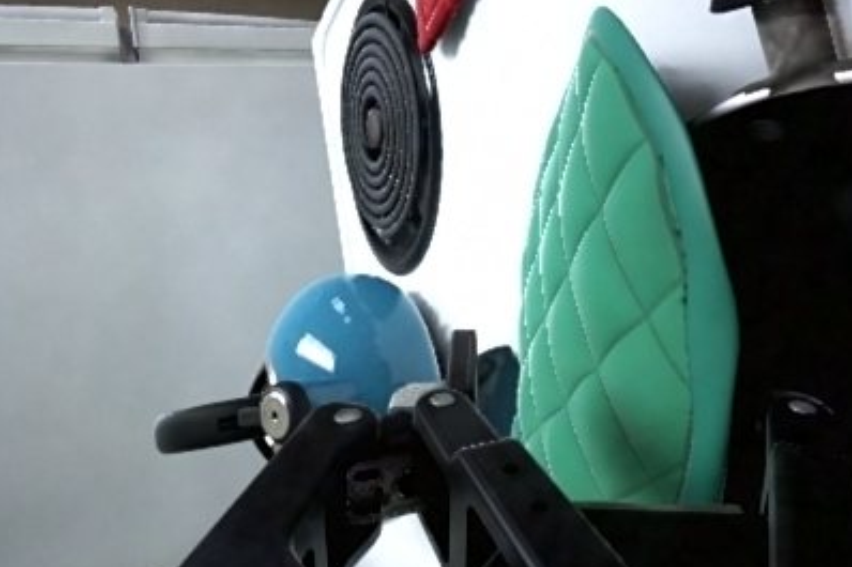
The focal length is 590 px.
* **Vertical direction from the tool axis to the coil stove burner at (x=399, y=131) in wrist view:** up
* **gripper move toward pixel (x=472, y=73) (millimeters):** 34 left; 82 up; 227 forward
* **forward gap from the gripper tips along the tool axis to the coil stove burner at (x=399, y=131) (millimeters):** 316
